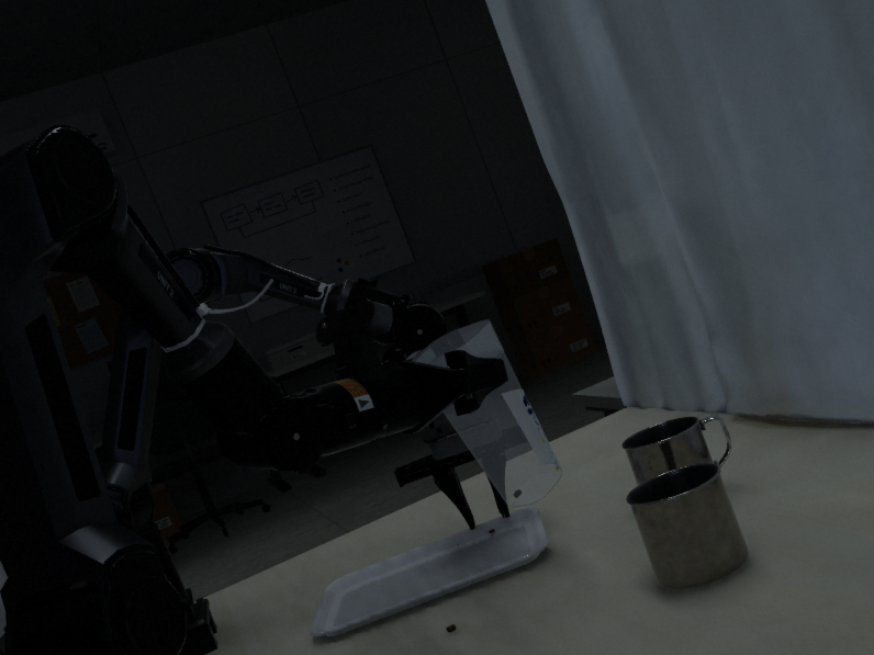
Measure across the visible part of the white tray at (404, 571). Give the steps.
Real size: about 26.1 cm
Edge pixels: (315, 614), (544, 528)
Size in pixels = sqrt((544 - 315)^2 + (614 - 528)^2) = 245 px
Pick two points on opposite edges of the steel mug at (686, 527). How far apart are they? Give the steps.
Real size: about 7.8 cm
Edge pixels: (643, 543), (734, 511)
Size in pixels = sqrt((734 - 643)^2 + (543 - 511)^2) = 96 px
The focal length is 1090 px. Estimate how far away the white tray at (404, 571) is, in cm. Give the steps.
Distance = focal length * real size / size in pixels = 1090 * 26.1 / 245 = 116.1 cm
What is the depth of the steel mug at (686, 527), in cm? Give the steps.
Distance = focal length * real size / size in pixels = 1090 * 7.8 / 96 = 88.6 cm
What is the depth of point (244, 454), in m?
0.842
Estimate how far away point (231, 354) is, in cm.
80.0
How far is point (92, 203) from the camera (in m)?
0.687
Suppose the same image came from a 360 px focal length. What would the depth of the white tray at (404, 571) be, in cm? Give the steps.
Distance = focal length * real size / size in pixels = 360 * 26.1 / 245 = 38.4 cm
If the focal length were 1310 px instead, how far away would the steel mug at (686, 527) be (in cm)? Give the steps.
Distance = focal length * real size / size in pixels = 1310 * 7.8 / 96 = 106.4 cm
